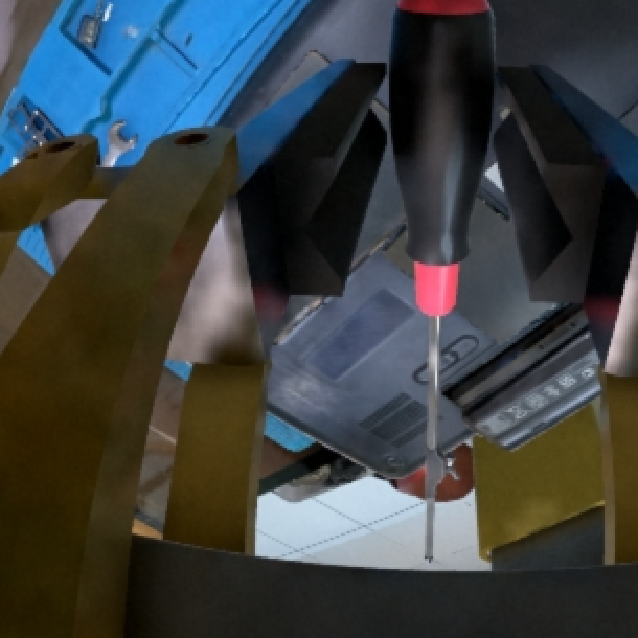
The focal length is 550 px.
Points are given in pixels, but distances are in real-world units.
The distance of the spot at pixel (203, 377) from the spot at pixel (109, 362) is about 4.1 cm.
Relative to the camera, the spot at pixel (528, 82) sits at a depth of 9.5 cm.
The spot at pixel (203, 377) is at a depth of 6.7 cm.
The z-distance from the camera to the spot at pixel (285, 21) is 21.9 cm.
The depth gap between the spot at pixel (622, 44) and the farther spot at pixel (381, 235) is 7.4 cm.
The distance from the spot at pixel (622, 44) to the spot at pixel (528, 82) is 11.9 cm.
